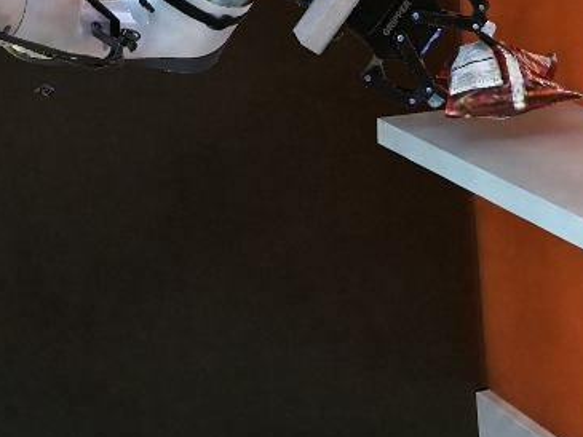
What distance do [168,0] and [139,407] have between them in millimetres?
583

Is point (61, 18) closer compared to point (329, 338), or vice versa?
point (61, 18)

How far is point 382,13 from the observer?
177.1 centimetres

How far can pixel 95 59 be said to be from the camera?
1502mm

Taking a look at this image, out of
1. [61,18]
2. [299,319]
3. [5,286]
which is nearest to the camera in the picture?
[61,18]

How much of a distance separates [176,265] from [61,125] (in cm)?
20.6

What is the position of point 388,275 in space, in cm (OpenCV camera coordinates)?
(11.1, 6.5, 219.8)

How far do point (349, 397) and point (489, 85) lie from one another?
0.570 m

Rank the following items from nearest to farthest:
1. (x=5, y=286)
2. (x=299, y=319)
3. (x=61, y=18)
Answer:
(x=61, y=18) → (x=5, y=286) → (x=299, y=319)

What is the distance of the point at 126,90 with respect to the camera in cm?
203.2

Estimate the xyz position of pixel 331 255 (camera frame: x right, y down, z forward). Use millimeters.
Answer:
(45, 42, 2165)

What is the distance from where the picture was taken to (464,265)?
7.320 feet

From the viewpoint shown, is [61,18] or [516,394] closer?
[61,18]

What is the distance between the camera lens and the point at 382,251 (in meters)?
2.187

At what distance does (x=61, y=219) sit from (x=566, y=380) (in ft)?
1.869

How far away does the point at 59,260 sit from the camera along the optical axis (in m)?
2.050

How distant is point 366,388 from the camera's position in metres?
2.223

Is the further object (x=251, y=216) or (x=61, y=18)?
(x=251, y=216)

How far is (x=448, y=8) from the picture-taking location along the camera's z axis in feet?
7.035

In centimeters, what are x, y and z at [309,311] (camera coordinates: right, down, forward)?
(2.0, 10.5, 217.2)

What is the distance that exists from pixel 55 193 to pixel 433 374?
514mm

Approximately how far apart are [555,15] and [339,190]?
0.347 meters

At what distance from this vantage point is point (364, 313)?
2198 mm
